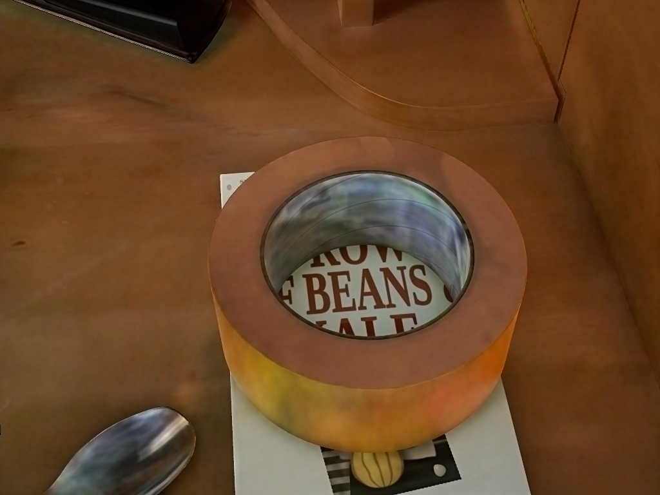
- Report the point-to-point distance between the orange tape roll seen at (351, 402) and point (408, 158). Reply in plain English.
- The orange tape roll seen at (351, 402) and point (408, 158) are 10.8 centimetres apart.
- Say the depth of the orange tape roll seen at (351, 402). Reply in plain English.
- The estimated depth of the orange tape roll seen at (351, 402) from the camera is 29.9 centimetres.
- Compute the depth of point (501, 225) in camera coordinates. Reply in plain English.
- From the look of it, point (501, 225) is 33.4 centimetres from the camera.
- Please report the distance between the lens and point (243, 407). Reply in plain English.
- The camera is separated from point (243, 407) by 33.9 centimetres.
- So how far away from us is point (446, 393) in this picture? Reply in plain English.
- Point (446, 393) sits 30.6 centimetres from the camera.
- I want to know how far point (243, 407) is from point (277, 397). Reply in plain English.
- Point (243, 407) and point (277, 397) are 2.8 centimetres apart.
- how far apart point (446, 393) and point (480, 372)
Reply in plain English.
- The straight-line distance between point (446, 393) and point (480, 372) is 1.5 centimetres.
